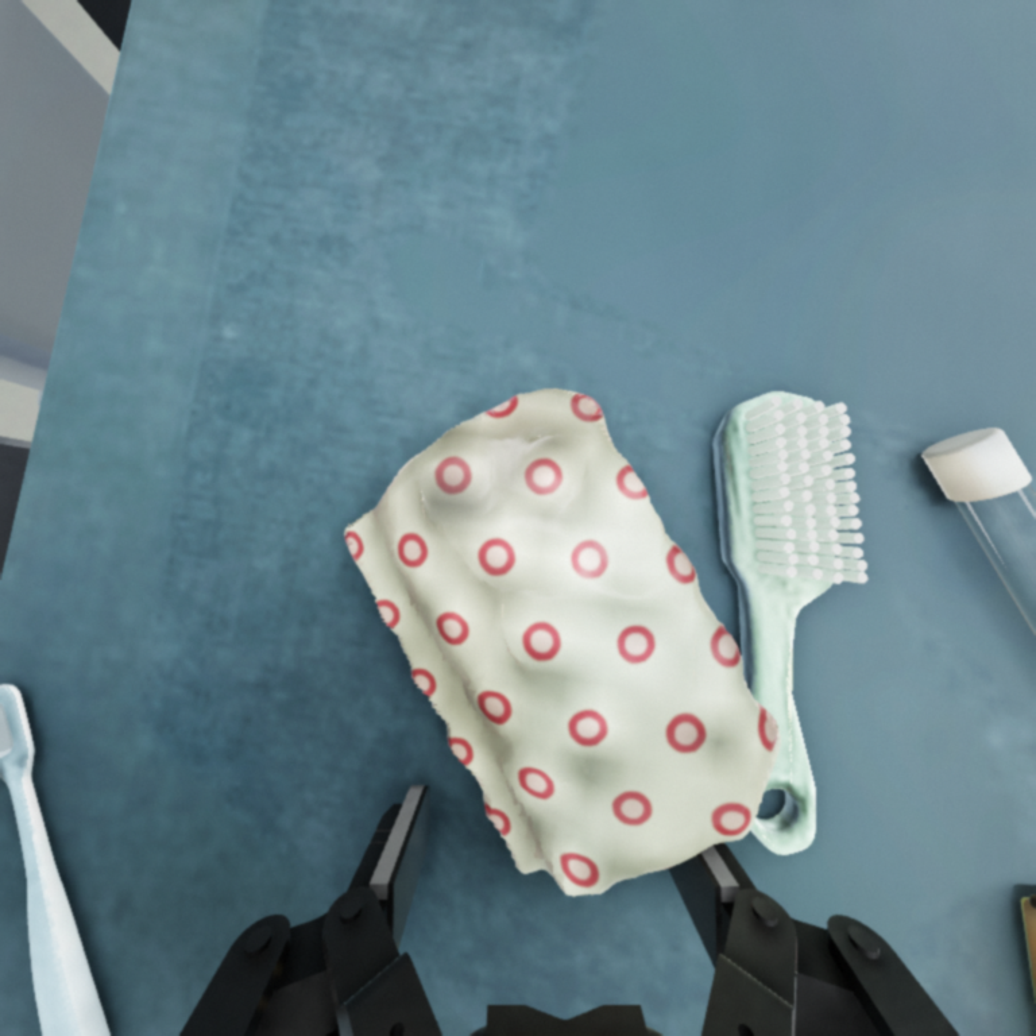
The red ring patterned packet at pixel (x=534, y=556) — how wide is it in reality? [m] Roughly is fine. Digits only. 0.09
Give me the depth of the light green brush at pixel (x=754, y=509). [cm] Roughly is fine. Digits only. 12
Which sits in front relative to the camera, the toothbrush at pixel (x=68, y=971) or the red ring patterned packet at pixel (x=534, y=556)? red ring patterned packet
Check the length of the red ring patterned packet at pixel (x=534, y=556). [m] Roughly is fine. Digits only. 0.14
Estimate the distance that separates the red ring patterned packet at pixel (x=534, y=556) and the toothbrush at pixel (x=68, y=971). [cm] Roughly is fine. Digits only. 23
